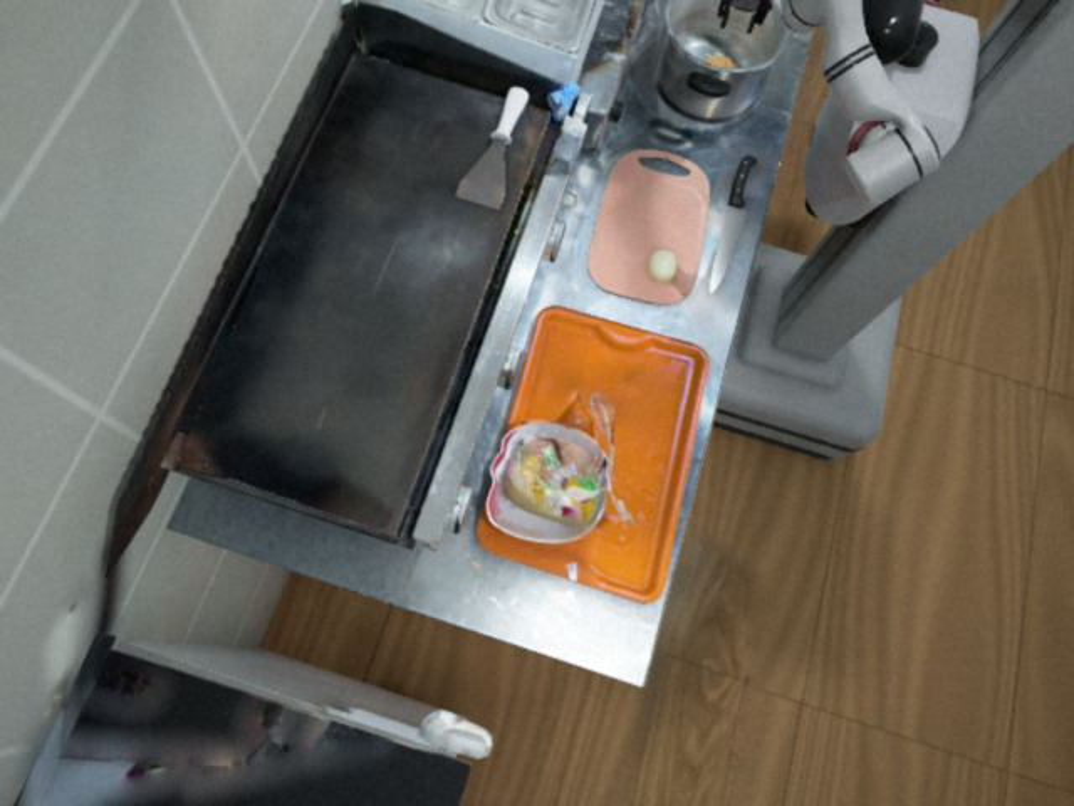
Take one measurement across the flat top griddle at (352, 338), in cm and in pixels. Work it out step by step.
Actual span ≈ 44.7 cm
Edges: (221, 281), (491, 398)
Span in the image = sqrt((491 - 221)^2 + (398 - 281)^2) = 294 px
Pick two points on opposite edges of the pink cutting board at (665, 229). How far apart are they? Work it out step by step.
Actual span ≈ 21.9 cm
Edges: (597, 214), (704, 238)
Span in the image = sqrt((704 - 597)^2 + (238 - 214)^2) = 110 px
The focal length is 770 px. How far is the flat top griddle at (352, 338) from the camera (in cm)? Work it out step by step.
Depth = focal length * actual span / span in the image = 770 * 44.7 / 294 = 117.1 cm
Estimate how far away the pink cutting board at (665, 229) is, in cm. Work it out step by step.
Depth = focal length * actual span / span in the image = 770 * 21.9 / 110 = 153.3 cm
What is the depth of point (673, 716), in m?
2.057
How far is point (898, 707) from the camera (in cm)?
209.7
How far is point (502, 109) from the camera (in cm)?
134.7
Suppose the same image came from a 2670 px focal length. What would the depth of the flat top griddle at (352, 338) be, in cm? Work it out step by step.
Depth = focal length * actual span / span in the image = 2670 * 44.7 / 294 = 405.9 cm
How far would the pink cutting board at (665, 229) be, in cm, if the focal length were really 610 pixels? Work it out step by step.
Depth = focal length * actual span / span in the image = 610 * 21.9 / 110 = 121.4 cm
